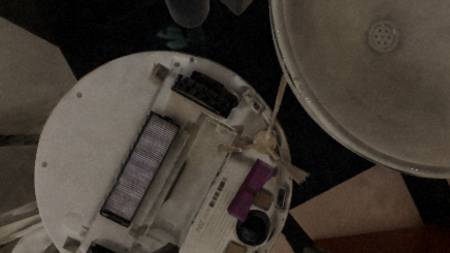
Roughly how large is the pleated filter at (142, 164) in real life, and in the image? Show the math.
Physical size ~ 15.2 cm
Edge pixels: (113, 221), (167, 116)
Size in pixels = sqrt((167 - 113)**2 + (221 - 116)**2) = 118 px
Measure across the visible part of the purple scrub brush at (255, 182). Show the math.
Physical size ~ 7.7 cm
Edge pixels: (234, 217), (267, 163)
Size in pixels = sqrt((267 - 234)**2 + (217 - 163)**2) = 63 px
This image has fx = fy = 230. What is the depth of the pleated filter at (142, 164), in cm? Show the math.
Depth = focal length * physical size / size in pixels = 230 * 15.2 / 118 = 29.6 cm
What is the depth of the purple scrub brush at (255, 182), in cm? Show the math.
Depth = focal length * physical size / size in pixels = 230 * 7.7 / 63 = 28.1 cm
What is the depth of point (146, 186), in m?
0.301
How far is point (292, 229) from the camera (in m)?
0.532
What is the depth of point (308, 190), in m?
0.400
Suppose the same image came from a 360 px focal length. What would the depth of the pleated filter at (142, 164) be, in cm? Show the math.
Depth = focal length * physical size / size in pixels = 360 * 15.2 / 118 = 46.4 cm
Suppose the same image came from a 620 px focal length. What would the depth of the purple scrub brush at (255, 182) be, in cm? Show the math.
Depth = focal length * physical size / size in pixels = 620 * 7.7 / 63 = 75.8 cm
